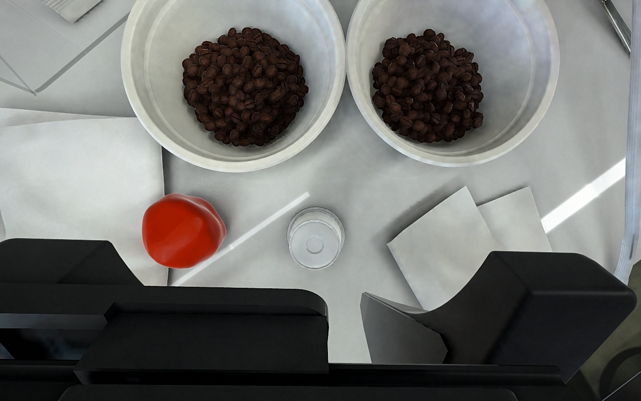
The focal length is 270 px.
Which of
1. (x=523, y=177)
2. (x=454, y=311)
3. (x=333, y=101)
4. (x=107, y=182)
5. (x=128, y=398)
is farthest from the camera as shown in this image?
(x=523, y=177)

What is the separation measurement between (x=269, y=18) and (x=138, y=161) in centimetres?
15.7

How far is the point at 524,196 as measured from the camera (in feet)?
0.806

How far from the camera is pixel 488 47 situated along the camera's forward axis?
0.761 ft

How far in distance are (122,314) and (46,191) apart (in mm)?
258

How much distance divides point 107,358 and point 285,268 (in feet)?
0.704

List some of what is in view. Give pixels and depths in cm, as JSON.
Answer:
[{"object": "metal spoon", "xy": [618, 20], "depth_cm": 24.6}, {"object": "red tomato", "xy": [168, 229], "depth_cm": 18.8}, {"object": "beans", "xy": [391, 115], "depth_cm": 22.1}, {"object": "small white plastic cup", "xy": [315, 231], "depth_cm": 19.5}]

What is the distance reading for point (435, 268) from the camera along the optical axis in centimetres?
23.0

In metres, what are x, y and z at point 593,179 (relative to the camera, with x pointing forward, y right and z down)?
(0.252, 0.252, -0.020)

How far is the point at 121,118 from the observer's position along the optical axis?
21.0 centimetres

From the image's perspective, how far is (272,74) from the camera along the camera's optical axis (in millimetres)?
222

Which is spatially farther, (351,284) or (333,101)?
(351,284)

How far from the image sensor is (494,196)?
249 mm

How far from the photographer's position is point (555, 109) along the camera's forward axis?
25.1cm

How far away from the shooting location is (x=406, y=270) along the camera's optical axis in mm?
233

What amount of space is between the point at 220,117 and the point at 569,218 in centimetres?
32.2

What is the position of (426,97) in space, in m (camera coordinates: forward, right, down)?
(0.216, 0.084, -0.082)

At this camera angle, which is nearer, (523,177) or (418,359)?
(418,359)
